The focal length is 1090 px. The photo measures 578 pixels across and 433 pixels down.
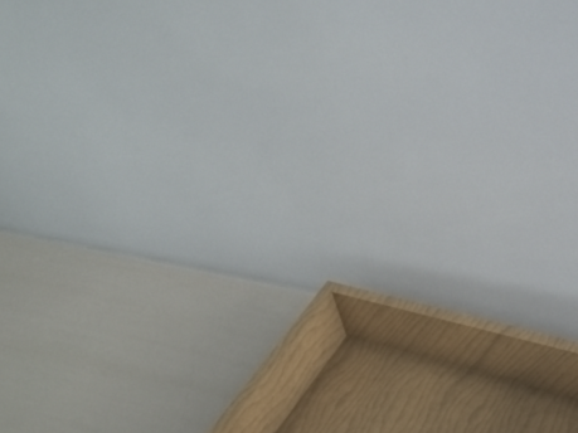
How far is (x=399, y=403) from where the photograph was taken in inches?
24.92

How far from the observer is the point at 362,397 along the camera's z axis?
0.645m

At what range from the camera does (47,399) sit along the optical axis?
72.5 cm

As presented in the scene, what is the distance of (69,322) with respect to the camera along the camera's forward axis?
778 millimetres

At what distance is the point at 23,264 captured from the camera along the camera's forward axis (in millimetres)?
845

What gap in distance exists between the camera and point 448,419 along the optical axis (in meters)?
0.613

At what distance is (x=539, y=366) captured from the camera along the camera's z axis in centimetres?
59.9

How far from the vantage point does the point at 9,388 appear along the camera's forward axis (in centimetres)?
74.3
